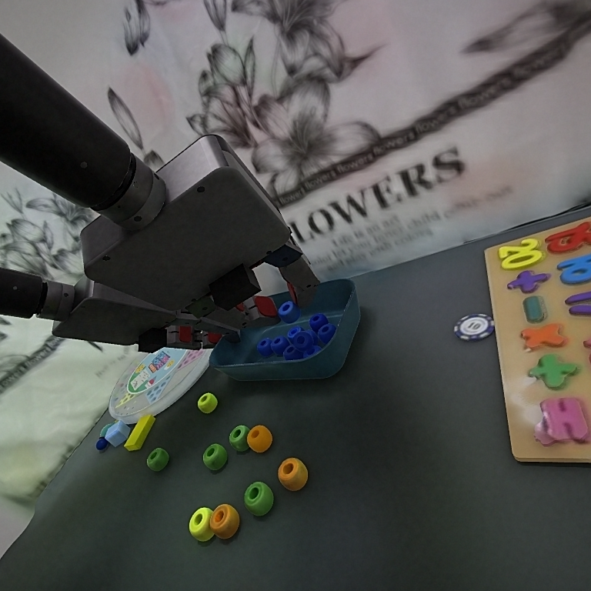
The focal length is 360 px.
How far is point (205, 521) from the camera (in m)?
0.36
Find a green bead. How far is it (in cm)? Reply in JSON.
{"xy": [262, 495], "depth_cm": 34.9}
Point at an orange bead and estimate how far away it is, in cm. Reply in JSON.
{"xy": [225, 523], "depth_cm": 34.8}
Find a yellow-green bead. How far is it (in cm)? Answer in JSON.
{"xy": [203, 519], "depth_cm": 36.6}
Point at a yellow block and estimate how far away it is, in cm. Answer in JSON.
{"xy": [137, 439], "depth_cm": 57.5}
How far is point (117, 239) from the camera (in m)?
0.26
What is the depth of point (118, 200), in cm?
22.3
